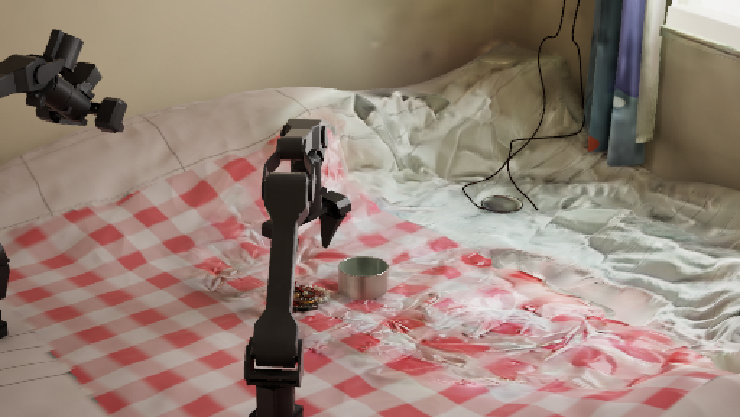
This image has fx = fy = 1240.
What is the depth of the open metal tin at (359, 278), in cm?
243.0
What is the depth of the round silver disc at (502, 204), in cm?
287.3
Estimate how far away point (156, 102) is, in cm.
318.4
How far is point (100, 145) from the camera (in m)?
2.947
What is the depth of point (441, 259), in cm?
259.5
